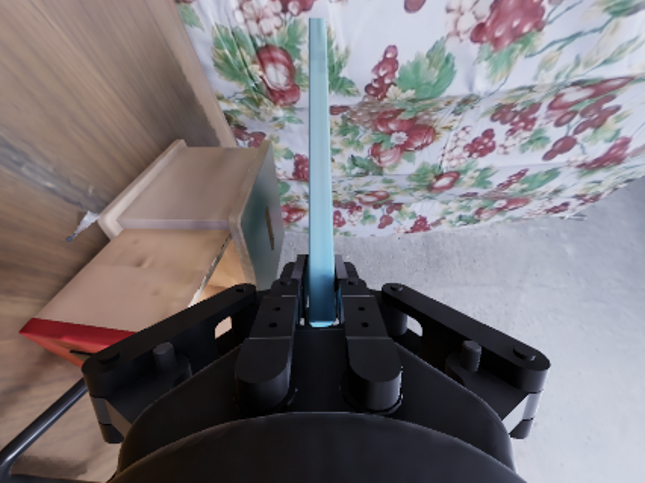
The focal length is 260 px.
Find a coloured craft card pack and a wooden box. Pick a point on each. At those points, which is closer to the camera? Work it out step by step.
Coloured craft card pack: pixel (321, 268), depth ≈ 13.0 cm
Wooden box: pixel (250, 199), depth ≈ 22.5 cm
Depths: 13.0 < 22.5
Closer to the camera: coloured craft card pack
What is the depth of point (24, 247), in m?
0.155
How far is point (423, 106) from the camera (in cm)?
43.7
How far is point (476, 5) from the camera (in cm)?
31.3
